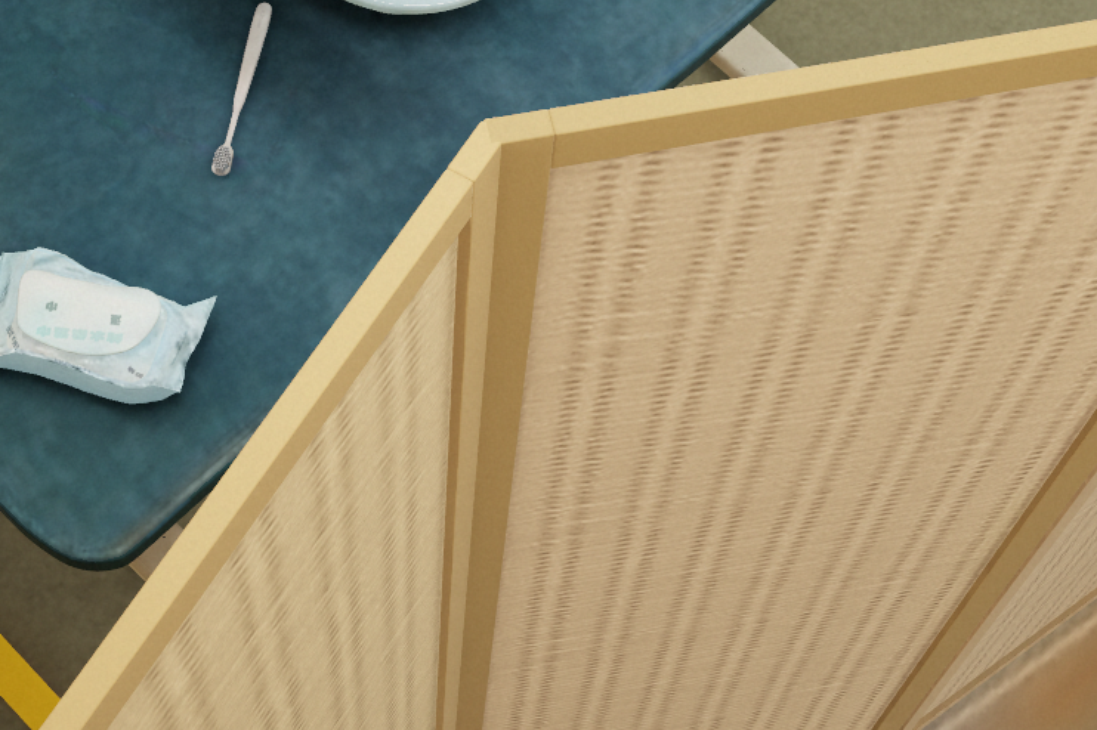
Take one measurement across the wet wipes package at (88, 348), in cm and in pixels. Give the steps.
True span ~ 9.8 cm
Opposite edges: (77, 388), (108, 278)
Apparent span = sqrt((108 - 77)**2 + (388 - 278)**2) = 114 px
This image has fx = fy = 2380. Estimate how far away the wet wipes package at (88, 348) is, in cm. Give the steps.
Depth = focal length * true span / apparent span = 2380 * 9.8 / 114 = 204.6 cm
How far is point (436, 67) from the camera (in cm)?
224.7
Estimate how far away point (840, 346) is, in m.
1.527
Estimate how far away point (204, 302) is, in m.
2.074
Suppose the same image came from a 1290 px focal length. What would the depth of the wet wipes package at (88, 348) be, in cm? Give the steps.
Depth = focal length * true span / apparent span = 1290 * 9.8 / 114 = 110.9 cm
